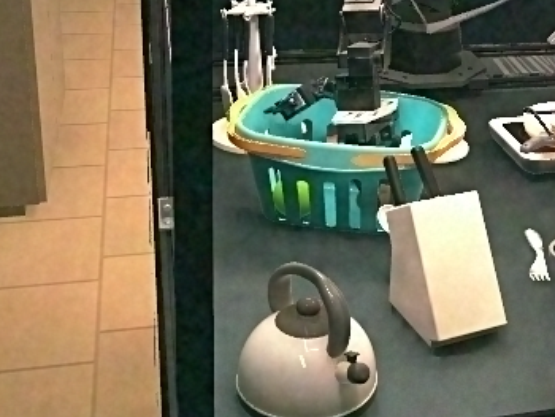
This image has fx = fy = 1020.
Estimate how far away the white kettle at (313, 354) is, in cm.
90.6
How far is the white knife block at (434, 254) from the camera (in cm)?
99.9
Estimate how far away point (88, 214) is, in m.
2.822
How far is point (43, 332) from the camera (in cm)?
228.9
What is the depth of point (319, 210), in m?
1.191
